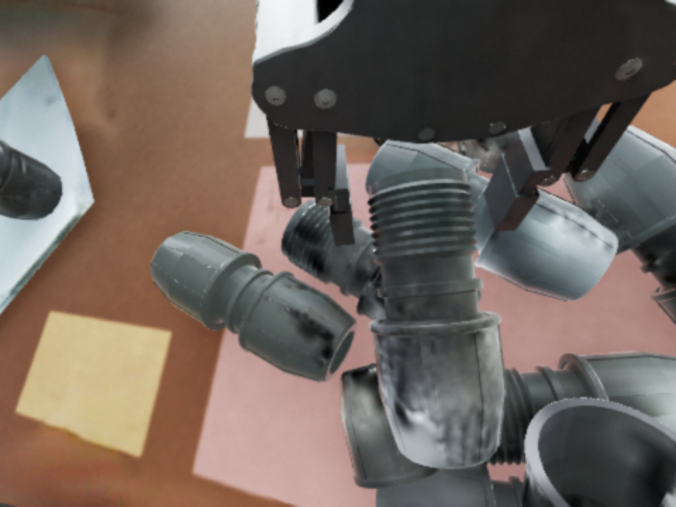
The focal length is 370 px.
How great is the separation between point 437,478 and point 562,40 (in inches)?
6.16

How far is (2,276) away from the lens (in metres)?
0.263

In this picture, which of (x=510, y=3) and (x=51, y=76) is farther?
(x=51, y=76)

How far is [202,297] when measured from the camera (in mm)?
185

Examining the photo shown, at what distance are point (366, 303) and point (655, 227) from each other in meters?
0.123

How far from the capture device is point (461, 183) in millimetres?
125

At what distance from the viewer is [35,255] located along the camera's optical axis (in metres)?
0.260

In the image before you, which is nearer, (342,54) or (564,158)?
(342,54)

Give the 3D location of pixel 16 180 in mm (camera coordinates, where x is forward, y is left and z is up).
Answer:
(234, 202, 45)

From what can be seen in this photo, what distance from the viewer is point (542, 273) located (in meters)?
0.159

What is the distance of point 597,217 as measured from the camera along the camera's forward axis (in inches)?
6.68

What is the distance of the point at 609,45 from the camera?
0.223ft

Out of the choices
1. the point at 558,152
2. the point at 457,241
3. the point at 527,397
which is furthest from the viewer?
the point at 527,397

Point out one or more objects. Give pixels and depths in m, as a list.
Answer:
- pipe fitting [462, 347]: 0.115 m

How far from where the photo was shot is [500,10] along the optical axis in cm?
6.1

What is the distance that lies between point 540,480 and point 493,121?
9.7 centimetres

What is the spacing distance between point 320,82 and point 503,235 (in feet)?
0.396

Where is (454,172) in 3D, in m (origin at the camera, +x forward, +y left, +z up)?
(0.126, -0.040, 0.028)
